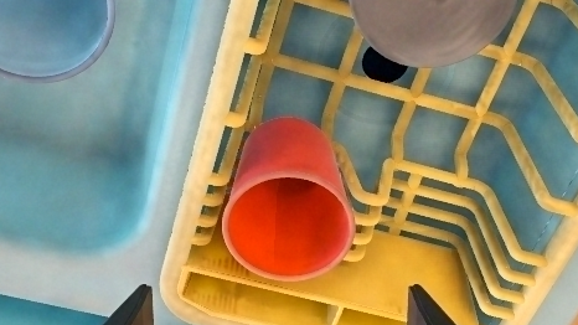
Give me the width of the red cup at (273, 197), please. (in cm)
About 4.1 centimeters.
